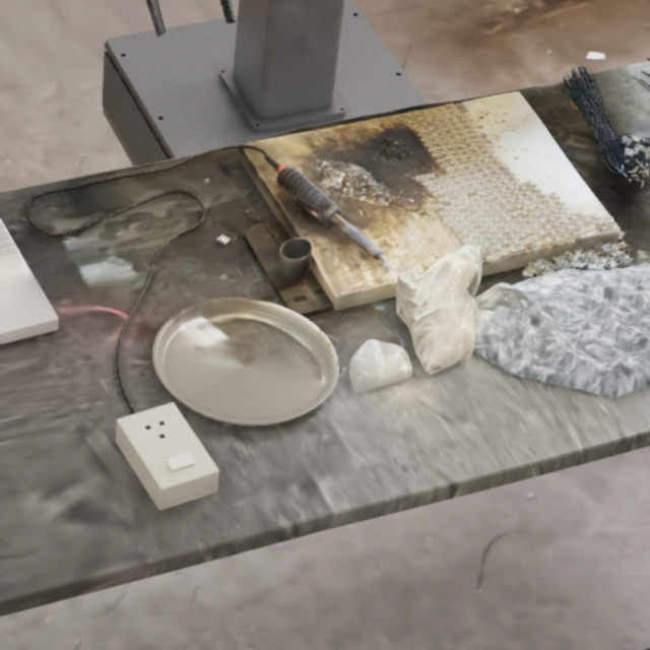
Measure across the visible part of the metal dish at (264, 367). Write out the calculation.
Actual size ≈ 25.8 cm
Edges: (153, 361), (338, 361)
Apparent size = 338 - 153 = 185 px
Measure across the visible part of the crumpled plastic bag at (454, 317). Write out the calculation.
Actual size ≈ 14.9 cm
Edges: (432, 265), (472, 356)
Apparent size = sqrt((472 - 432)^2 + (356 - 265)^2) = 99 px
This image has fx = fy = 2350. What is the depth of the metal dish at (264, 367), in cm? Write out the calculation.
Depth = focal length * actual size / apparent size = 2350 * 25.8 / 185 = 327.7 cm
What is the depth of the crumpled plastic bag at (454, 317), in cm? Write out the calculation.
Depth = focal length * actual size / apparent size = 2350 * 14.9 / 99 = 353.7 cm
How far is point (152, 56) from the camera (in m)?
4.438
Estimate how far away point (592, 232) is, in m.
3.518
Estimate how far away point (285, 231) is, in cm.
349.0
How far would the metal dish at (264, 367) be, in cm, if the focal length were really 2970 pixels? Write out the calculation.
Depth = focal length * actual size / apparent size = 2970 * 25.8 / 185 = 414.2 cm
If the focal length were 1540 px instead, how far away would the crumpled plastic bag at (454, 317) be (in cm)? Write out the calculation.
Depth = focal length * actual size / apparent size = 1540 * 14.9 / 99 = 231.8 cm
